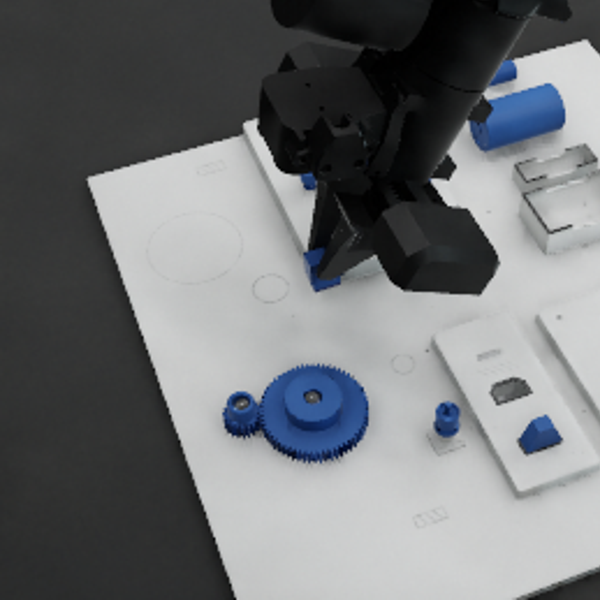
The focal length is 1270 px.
breadth of the large blue gear at x=288, y=415 = 6.2 centimeters
the thick blue cylinder at x=529, y=119 observed depth = 85.5 centimeters
the thick blue cylinder at x=529, y=119–the blue gear at x=242, y=425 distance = 29.7 centimeters
